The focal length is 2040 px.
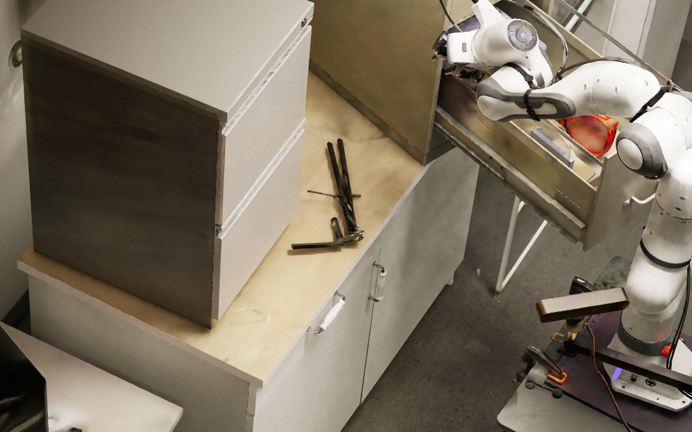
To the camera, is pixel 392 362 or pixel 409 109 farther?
pixel 392 362

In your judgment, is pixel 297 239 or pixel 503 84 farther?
pixel 297 239

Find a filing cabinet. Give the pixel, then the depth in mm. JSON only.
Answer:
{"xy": [146, 111], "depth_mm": 4090}

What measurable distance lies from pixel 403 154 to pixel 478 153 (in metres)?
0.25

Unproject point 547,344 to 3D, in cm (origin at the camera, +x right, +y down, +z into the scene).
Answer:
(56.3, 36.0, 569.1)

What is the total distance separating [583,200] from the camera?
176.70 inches

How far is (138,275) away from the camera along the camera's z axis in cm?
447.2

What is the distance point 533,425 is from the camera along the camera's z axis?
14.397 ft

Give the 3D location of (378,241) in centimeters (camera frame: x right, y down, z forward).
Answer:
(7.8, 6.2, 485.9)

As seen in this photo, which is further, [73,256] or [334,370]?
[334,370]

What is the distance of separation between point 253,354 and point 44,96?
73.2 centimetres

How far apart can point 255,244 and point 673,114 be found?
1001 mm

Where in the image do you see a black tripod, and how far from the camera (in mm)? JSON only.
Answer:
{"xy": [347, 212], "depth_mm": 4707}

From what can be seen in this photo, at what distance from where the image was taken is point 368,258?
15.878ft

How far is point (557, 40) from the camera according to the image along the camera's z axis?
15.854 ft

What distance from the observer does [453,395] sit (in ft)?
18.19

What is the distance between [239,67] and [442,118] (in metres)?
0.82

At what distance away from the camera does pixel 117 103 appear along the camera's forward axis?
4.12 meters

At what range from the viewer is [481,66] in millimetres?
4356
